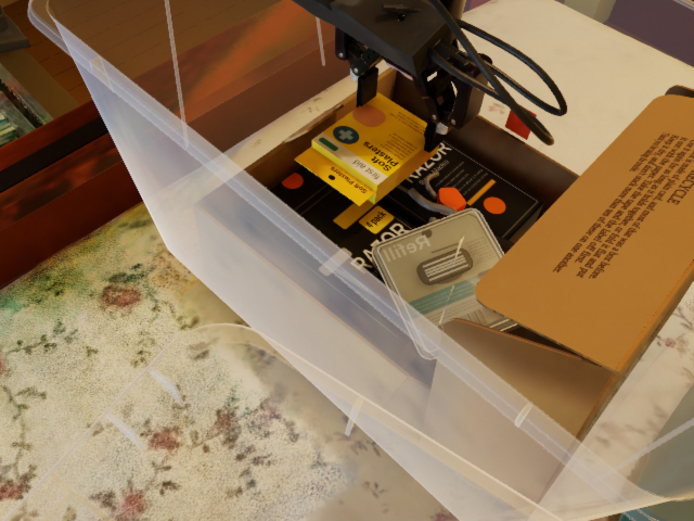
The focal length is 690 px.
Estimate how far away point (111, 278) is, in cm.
66.4
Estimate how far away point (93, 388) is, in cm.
59.6
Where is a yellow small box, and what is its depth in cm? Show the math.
Position in the image: (365, 148)
Opposite edges: (341, 118), (397, 185)
Size in pixels = sqrt((397 - 341)^2 + (185 - 118)^2) = 87 px
Physical size ≈ 8.1 cm
Depth = focal length * physical size / size in pixels = 690 * 8.1 / 87 = 64.2 cm
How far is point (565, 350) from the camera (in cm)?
62.8
